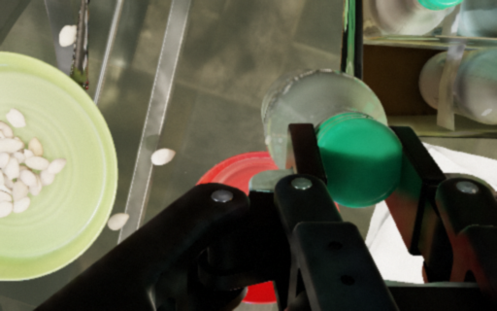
- Is the fingertip distance to the silver spoon located at (82,63) shorter than 450 millimeters? True or false?
- true
- What side-to-side motion aligns the claw with the green plate located at (51,224)?
- 196 millimeters left
- Tell me the end-effector-frame translation to the pumpkin seed located at (36,160).
- 203 millimeters left, then 126 millimeters down, then 246 millimeters forward
- Teleop check — nudging the hand 100 millimeters forward, would it still be short of the green plate located at (51,224)? True or false?
- true
- How much do I need to move up or down, in my own frame, to center the gripper on the green plate located at (51,224)?
- 181 millimeters down
